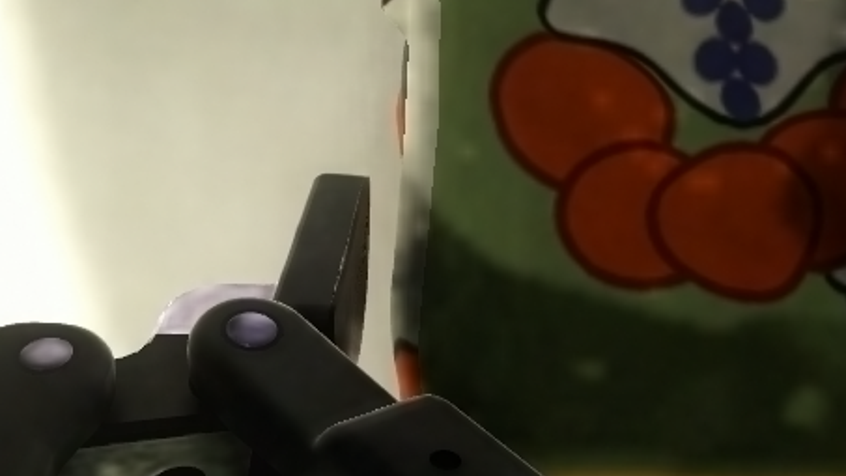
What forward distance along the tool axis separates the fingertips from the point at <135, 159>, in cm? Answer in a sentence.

For the fingertips to be even with the point at <135, 159>, the arm must advance 5.8 centimeters.

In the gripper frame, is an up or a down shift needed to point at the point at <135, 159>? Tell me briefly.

You'd move down.

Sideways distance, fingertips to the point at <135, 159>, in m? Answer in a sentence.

To be in line with the point at <135, 159>, the fingertips should slide 0.096 meters to the left.

